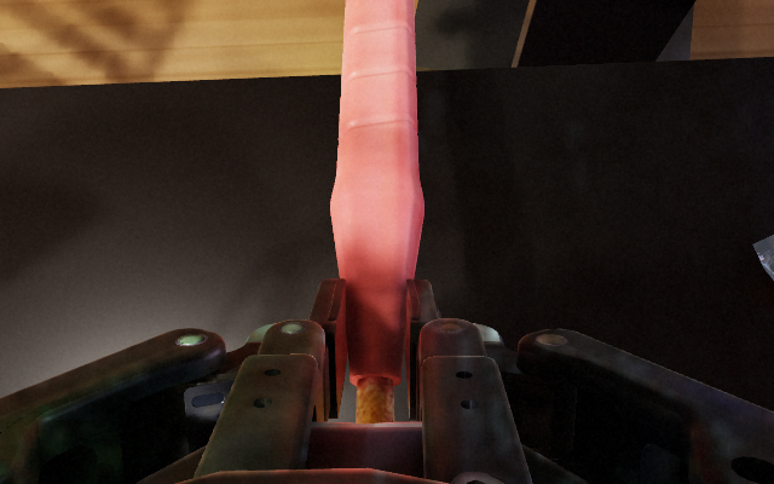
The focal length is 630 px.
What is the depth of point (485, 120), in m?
0.31
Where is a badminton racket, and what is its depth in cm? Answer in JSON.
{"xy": [381, 34], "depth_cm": 20.3}
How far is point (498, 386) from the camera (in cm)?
9.0
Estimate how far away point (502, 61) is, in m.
1.06
